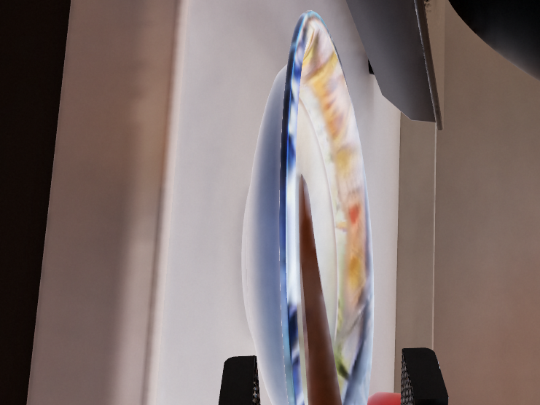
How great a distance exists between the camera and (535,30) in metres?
0.378

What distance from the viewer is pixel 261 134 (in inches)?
9.06

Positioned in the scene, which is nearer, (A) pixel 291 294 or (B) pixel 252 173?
(A) pixel 291 294

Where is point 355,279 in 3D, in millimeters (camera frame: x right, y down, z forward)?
(43, 39, 357)

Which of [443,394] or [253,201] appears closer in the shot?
[443,394]

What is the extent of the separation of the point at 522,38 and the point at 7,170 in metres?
0.286

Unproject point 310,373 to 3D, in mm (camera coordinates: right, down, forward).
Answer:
(9, 38, 158)

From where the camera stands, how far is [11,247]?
23.7 centimetres

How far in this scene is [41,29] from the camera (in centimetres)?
25.0

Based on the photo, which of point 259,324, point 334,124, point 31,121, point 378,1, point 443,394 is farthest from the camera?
point 378,1

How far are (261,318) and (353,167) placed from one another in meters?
0.152

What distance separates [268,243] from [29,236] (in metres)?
0.081

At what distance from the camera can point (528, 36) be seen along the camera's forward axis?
38.8cm

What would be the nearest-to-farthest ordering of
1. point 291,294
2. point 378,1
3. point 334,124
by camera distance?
point 291,294, point 334,124, point 378,1

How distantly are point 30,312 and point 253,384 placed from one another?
0.098 metres

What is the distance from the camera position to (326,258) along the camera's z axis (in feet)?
1.142

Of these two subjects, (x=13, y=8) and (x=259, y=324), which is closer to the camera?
(x=259, y=324)

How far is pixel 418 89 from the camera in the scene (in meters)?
0.486

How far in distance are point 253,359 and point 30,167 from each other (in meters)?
0.113

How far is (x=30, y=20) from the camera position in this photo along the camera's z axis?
0.827ft

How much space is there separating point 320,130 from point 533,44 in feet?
0.479

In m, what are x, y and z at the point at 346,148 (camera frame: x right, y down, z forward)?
(0.037, -0.026, 0.347)

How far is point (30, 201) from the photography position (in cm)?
23.8
